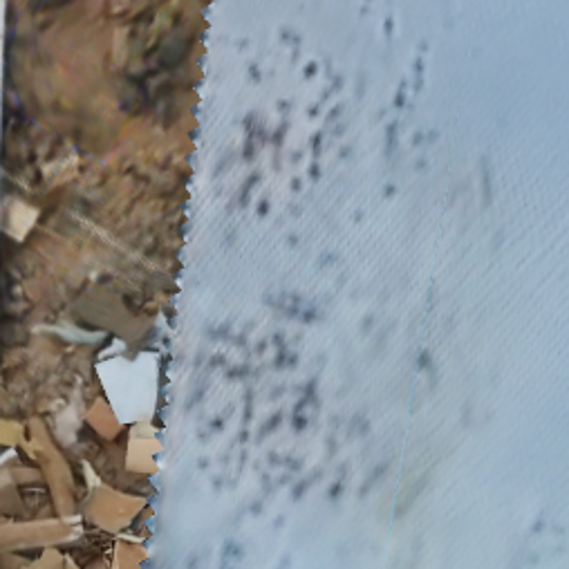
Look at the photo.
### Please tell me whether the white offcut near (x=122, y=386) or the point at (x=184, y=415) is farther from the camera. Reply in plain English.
Probably the white offcut near (x=122, y=386).

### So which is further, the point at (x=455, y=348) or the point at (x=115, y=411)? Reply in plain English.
I think the point at (x=115, y=411).

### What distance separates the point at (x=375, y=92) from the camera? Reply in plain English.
I'd say 150mm.

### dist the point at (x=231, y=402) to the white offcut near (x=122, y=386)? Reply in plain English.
Approximately 903mm.

